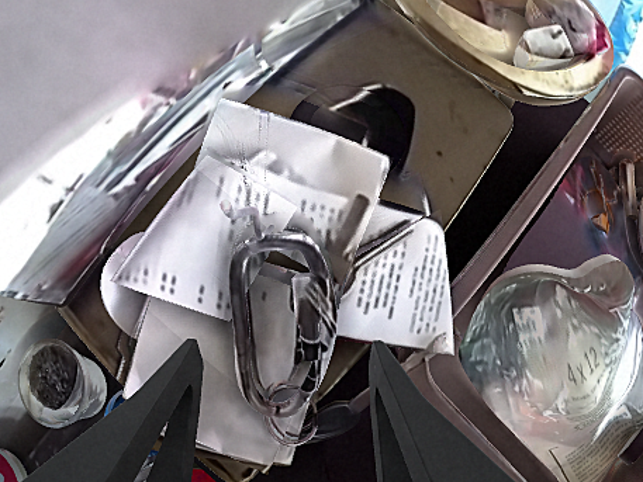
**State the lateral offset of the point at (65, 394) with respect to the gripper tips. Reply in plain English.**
My estimate is 23.5cm to the left.

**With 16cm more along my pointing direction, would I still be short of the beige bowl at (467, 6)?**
Yes

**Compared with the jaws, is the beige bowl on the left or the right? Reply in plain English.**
Right, no doubt.

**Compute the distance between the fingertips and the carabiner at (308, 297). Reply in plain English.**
The fingertips are 2.5cm from the carabiner.

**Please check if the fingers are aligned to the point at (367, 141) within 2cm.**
No

